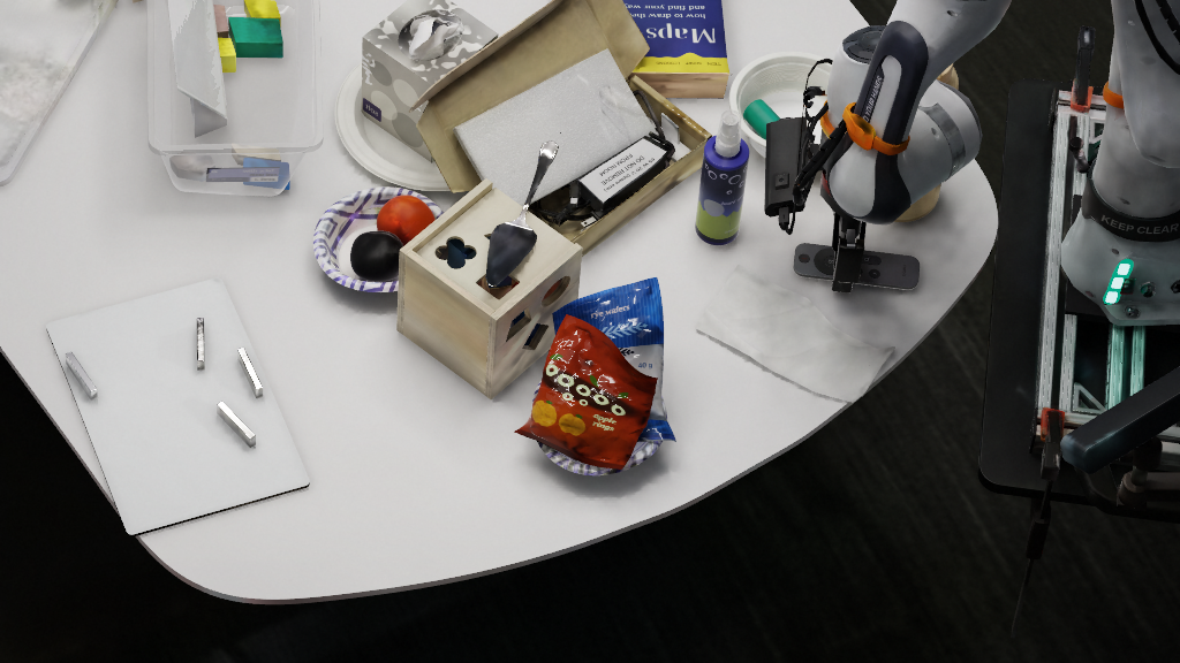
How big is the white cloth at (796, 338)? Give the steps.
Physical size ≈ 20.1 cm
Endpoints: (718, 294), (872, 380)
Size in the image = sqrt((872 - 718)^2 + (380 - 294)^2) = 176 px
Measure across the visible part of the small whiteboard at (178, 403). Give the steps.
Physical size ≈ 20.4 cm
Endpoints: (89, 439), (262, 371)
Size in the image = sqrt((262 - 89)^2 + (439 - 371)^2) = 186 px
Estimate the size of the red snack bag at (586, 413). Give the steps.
Physical size ≈ 12.9 cm
Endpoints: (568, 456), (616, 345)
Size in the image = sqrt((616 - 568)^2 + (456 - 345)^2) = 121 px
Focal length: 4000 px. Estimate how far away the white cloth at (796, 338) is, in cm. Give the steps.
Distance from the camera = focal length * physical size / size in the image = 4000 * 20.1 / 176 = 456.8 cm
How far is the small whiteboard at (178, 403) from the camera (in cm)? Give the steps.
Distance from the camera = focal length * physical size / size in the image = 4000 * 20.4 / 186 = 438.7 cm
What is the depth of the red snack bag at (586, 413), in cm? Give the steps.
Distance from the camera = focal length * physical size / size in the image = 4000 * 12.9 / 121 = 426.4 cm
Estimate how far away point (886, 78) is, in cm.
408.9
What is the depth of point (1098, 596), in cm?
518.6
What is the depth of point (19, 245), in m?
4.452
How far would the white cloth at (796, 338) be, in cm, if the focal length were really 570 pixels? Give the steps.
Distance from the camera = focal length * physical size / size in the image = 570 * 20.1 / 176 = 65.1 cm
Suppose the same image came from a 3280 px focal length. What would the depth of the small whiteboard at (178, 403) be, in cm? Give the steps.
Distance from the camera = focal length * physical size / size in the image = 3280 * 20.4 / 186 = 359.7 cm
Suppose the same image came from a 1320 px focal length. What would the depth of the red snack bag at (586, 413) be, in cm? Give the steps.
Distance from the camera = focal length * physical size / size in the image = 1320 * 12.9 / 121 = 140.7 cm
